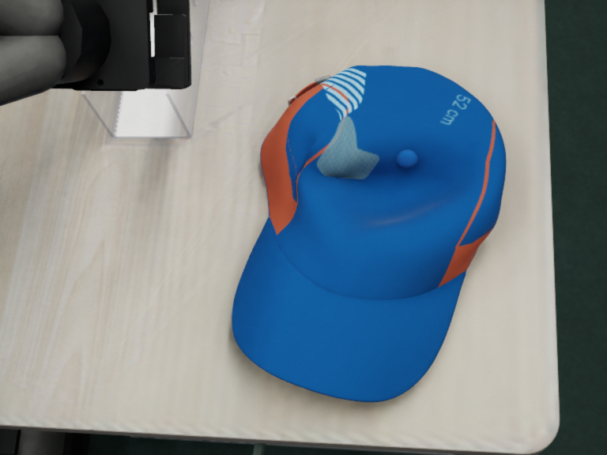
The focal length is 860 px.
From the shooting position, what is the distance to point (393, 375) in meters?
0.578

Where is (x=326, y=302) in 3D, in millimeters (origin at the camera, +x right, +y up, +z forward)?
(16, -51, 585)

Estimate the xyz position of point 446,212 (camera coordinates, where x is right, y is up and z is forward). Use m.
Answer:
(0.098, 0.010, 0.589)

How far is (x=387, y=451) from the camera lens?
124.9 centimetres

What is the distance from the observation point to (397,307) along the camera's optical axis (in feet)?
1.934

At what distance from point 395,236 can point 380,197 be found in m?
0.056

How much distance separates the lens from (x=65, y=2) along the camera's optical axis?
0.470m

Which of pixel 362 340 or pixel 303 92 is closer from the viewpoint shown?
pixel 362 340

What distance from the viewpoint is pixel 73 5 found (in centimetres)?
47.2

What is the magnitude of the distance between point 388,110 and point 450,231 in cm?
10.3

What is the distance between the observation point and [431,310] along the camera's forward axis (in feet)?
1.961

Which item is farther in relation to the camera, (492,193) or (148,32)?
(492,193)

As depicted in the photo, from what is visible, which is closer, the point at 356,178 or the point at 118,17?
the point at 118,17

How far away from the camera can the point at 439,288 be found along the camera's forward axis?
60.3 centimetres

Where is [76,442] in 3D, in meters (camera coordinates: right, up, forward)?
(-0.324, -0.307, 1.221)

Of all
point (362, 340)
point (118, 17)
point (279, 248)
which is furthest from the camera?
point (279, 248)

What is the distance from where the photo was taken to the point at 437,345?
23.46 inches

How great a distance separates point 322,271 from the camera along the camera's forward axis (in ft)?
1.949

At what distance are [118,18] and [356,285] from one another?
0.232 m

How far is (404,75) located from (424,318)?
0.179 meters

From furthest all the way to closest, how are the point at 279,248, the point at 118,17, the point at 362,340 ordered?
the point at 279,248, the point at 362,340, the point at 118,17

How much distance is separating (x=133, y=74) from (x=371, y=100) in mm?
186
